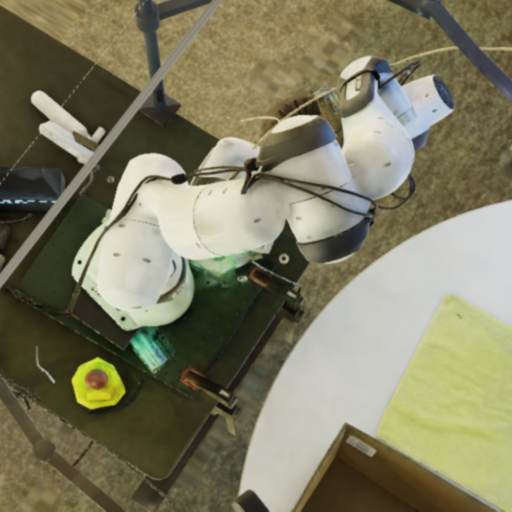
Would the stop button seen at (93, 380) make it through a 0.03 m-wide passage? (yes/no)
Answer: No.
